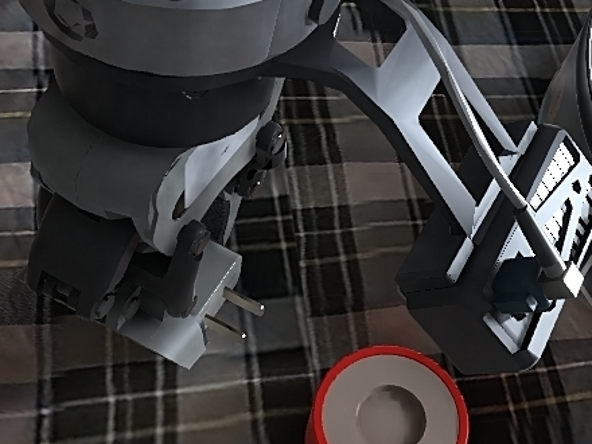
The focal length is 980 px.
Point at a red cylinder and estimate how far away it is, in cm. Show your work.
Position in the image: (369, 435)
Endpoints: (309, 418), (468, 418)
Size in the image = 468 - 309 = 159 px
True size ~ 5.3 cm
Depth = focal length * true size / size in the image = 980 * 5.3 / 159 = 32.7 cm
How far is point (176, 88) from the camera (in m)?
0.217
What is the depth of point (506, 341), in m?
0.248
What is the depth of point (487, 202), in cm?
25.8
